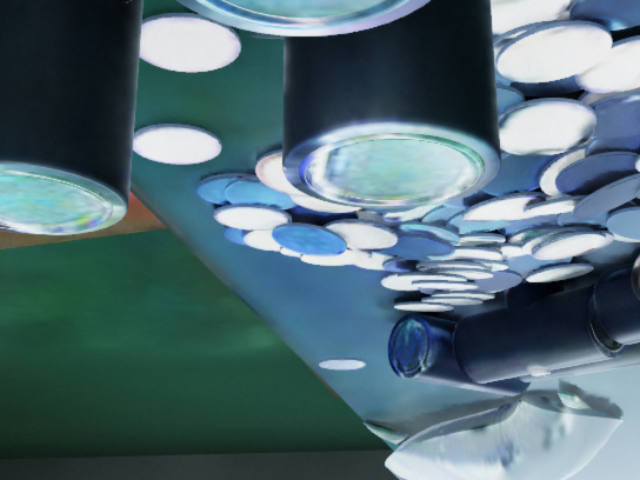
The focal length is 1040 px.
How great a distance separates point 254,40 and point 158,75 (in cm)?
4.9

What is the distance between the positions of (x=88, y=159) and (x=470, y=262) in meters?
0.389

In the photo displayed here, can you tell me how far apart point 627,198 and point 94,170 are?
33.5 centimetres

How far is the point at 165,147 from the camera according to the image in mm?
474

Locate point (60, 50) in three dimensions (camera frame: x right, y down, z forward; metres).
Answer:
(-0.059, -0.043, 0.233)

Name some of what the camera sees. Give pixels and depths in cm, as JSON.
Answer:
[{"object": "shiny disc", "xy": [560, 130], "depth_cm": 42.7}]

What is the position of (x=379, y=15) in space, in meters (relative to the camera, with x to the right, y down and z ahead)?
(0.009, -0.036, 0.164)

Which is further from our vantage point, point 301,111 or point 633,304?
point 633,304

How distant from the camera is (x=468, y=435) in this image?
108.8 cm

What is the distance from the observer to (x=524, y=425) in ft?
3.391

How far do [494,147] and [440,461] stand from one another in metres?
0.969

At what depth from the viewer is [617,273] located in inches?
24.97

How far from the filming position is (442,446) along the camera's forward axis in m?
1.127

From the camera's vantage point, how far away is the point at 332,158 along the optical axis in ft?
0.718

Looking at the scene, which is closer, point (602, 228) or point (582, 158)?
point (582, 158)

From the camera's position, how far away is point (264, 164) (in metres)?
0.486

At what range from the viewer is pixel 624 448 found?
1.432 m

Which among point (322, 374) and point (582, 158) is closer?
point (582, 158)
